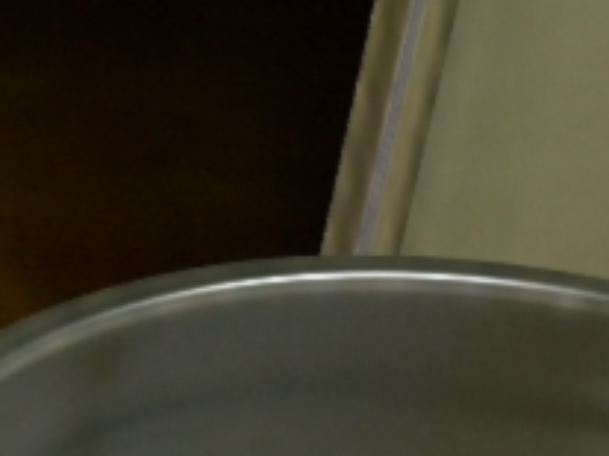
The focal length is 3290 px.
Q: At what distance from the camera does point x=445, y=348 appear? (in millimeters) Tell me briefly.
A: It's 637 millimeters away.
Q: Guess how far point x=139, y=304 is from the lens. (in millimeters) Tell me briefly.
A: Its depth is about 602 millimeters.
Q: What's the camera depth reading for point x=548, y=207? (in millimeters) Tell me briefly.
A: Somewhere near 2177 millimeters.
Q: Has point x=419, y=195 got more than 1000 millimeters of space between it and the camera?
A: yes
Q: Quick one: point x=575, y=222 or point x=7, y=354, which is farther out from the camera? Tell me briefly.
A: Point x=575, y=222, it's more distant.
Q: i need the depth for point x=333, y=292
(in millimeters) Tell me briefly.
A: It's 625 millimeters away.
